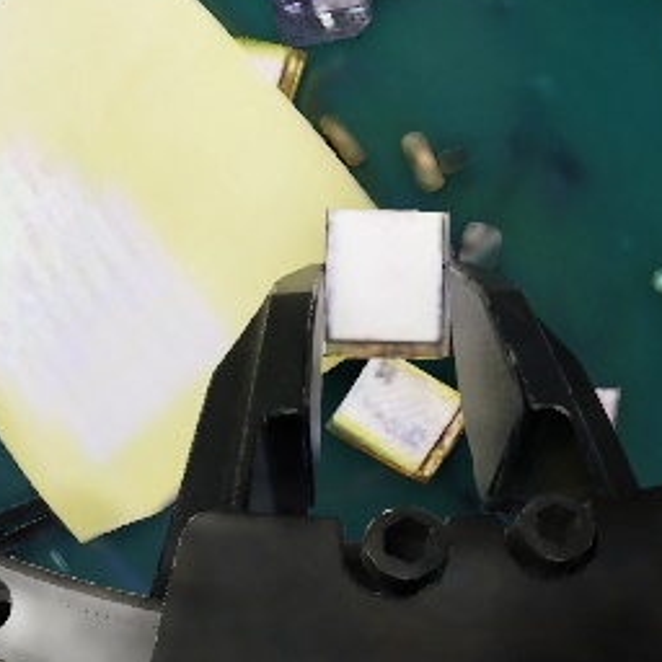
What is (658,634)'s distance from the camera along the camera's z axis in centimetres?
2.1

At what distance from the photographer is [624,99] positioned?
12.9 centimetres

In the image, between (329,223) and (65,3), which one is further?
(65,3)

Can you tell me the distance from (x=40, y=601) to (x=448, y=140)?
0.140m

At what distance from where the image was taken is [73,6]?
0.130 metres

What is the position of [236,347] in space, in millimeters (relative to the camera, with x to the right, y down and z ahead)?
(-15, 3, 78)

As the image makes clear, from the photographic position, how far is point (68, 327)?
0.142m

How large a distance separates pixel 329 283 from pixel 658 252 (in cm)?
11.1

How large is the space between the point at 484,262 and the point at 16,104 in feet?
0.544

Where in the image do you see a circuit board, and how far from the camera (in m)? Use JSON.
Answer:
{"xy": [303, 3], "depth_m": 0.128}

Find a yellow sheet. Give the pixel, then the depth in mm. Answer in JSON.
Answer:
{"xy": [53, 262], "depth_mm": 140}

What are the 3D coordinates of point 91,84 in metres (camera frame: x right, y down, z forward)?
(-0.079, -0.077, 0.132)

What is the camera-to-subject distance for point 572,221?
13.4 cm

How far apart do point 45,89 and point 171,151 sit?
0.060m

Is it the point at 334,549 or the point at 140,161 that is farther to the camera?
the point at 140,161

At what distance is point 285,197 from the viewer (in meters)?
0.132

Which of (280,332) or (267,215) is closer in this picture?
(280,332)

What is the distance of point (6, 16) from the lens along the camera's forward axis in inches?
5.18

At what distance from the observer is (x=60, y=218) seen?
13.8cm
